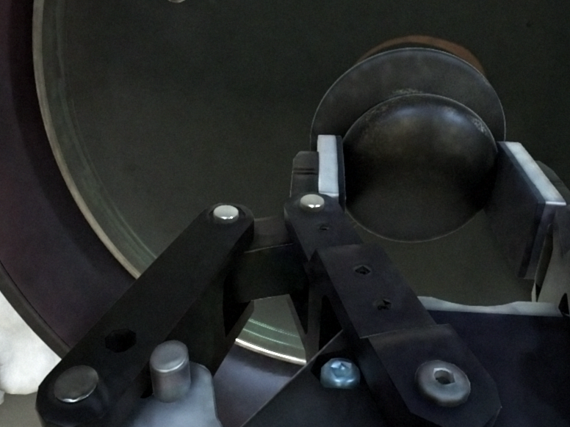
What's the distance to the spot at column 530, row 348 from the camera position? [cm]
8.8 cm
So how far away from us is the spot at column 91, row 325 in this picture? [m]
0.234 m
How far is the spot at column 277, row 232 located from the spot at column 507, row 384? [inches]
2.2 in
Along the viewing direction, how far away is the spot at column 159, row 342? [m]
0.086 m
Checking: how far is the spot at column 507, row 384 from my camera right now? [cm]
8.2 cm
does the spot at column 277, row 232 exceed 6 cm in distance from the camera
Yep
